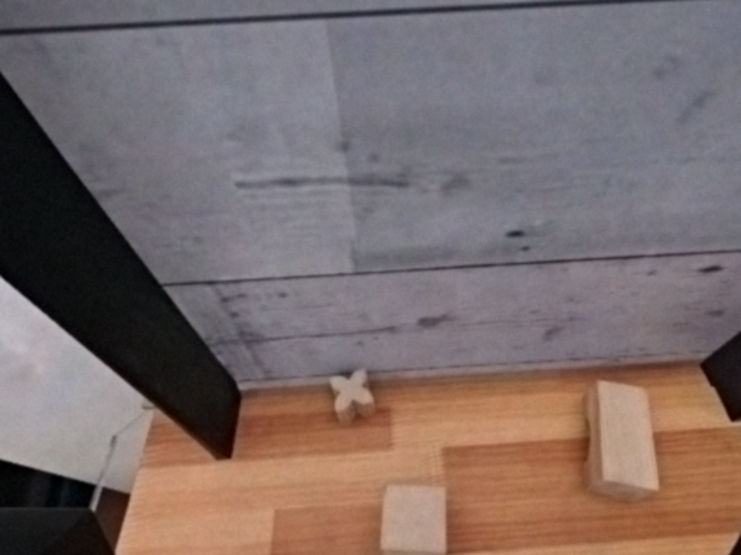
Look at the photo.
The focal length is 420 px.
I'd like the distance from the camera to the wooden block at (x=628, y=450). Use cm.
Its depth is about 23.7 cm.
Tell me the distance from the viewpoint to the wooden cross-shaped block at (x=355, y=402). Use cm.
26.7 cm from the camera.
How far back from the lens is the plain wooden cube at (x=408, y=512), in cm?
19.6 cm, roughly.
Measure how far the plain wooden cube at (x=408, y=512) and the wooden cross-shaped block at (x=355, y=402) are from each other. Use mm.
Best guess: 86 mm.
